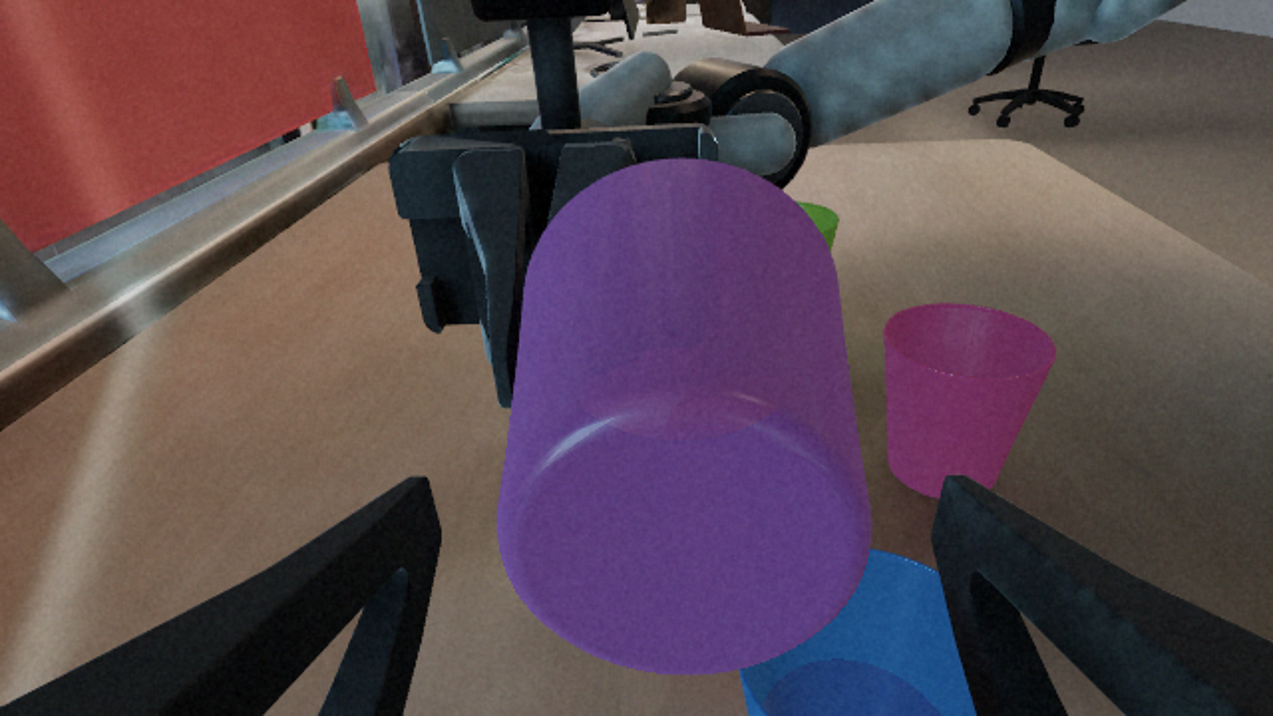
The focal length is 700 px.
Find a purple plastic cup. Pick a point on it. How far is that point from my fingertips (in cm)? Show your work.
Where the fingertips would meet: at (681, 504), depth ≈ 11.6 cm
Purple plastic cup: at (687, 287), depth ≈ 11.3 cm
Forward = object depth - fingertip depth = 11.3 - 11.6 = -0.3 cm
Right of the fingertips ≈ 0.1 cm
Down from the fingertips ≈ -3.5 cm
Total distance = √(forward² + right² + down²) = √((-0.3)² + 0.1² + (-3.5)²) = 3.5 cm
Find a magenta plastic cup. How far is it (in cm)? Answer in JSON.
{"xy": [963, 360], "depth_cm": 39.1}
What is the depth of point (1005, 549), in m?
0.090
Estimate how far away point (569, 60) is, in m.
0.224
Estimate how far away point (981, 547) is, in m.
0.097
